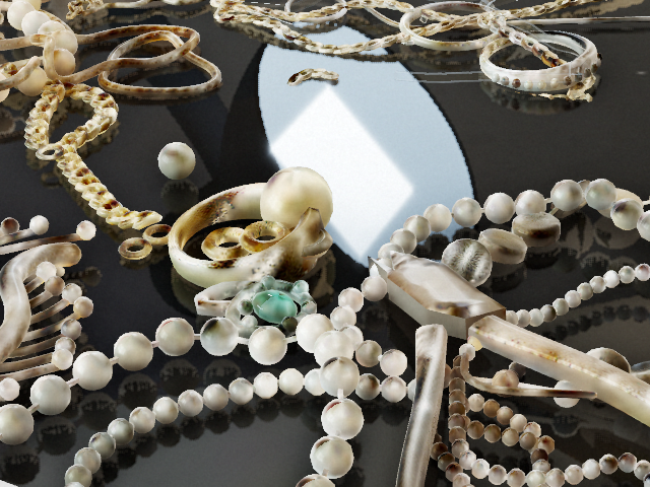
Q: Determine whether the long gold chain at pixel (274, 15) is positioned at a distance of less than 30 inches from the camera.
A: Yes
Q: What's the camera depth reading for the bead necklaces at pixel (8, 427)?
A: It's 10.1 inches away.
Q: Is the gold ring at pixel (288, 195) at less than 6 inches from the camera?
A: No
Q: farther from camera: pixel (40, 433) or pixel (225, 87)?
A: Pixel (225, 87) is more distant.
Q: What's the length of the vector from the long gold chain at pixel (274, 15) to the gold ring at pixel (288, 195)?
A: Best guess: 3.9 inches.
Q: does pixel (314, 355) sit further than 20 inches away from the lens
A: No
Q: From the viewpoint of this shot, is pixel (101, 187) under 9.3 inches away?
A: No
